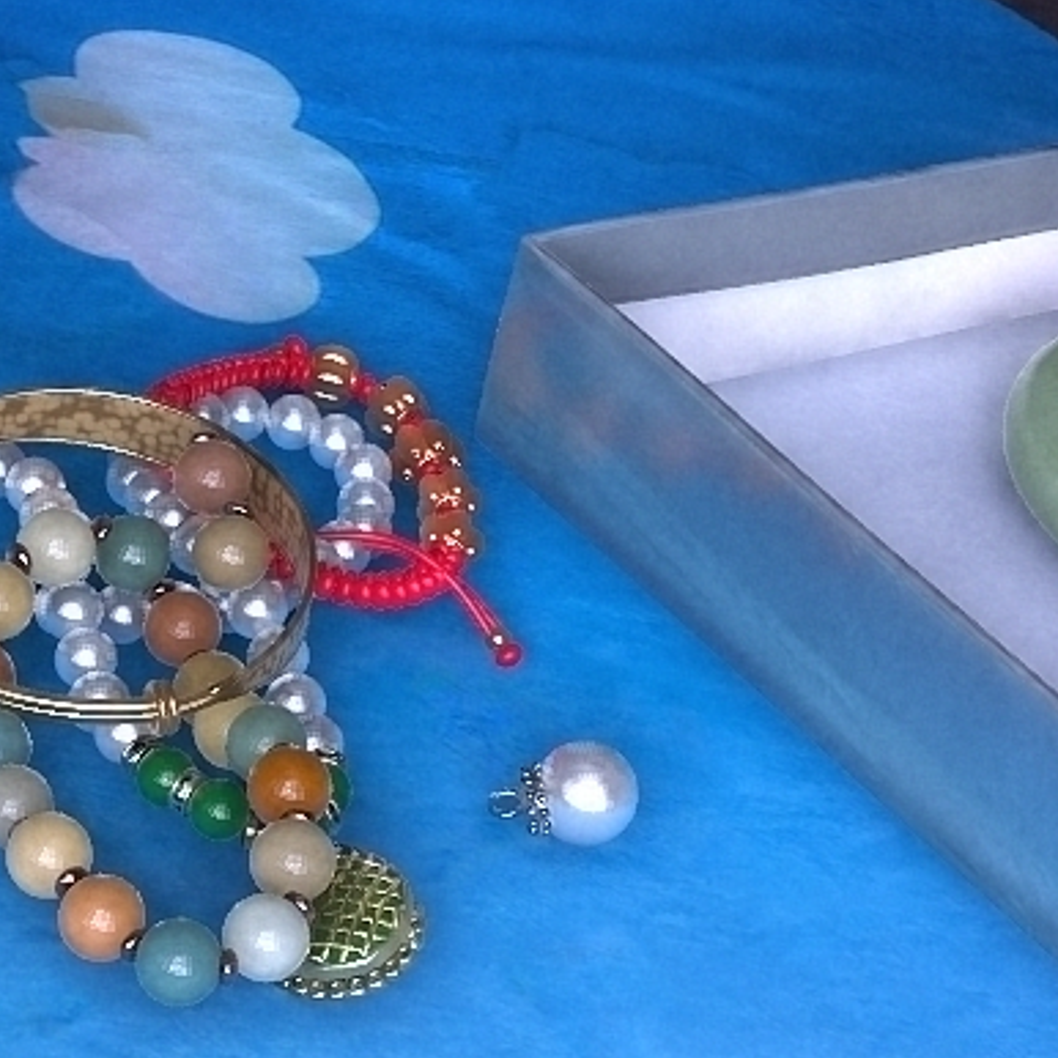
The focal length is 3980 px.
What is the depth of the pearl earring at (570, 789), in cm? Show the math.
Actual size: about 1.5 cm
Opposite edges: (520, 778), (635, 805)
Size in the image = sqrt((635 - 520)^2 + (805 - 778)^2) = 118 px
Distance from the camera = focal length * actual size / size in the image = 3980 * 1.5 / 118 = 50.6 cm
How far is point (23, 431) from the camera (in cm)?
54.2
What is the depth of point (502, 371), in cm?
59.0
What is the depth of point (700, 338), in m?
0.619
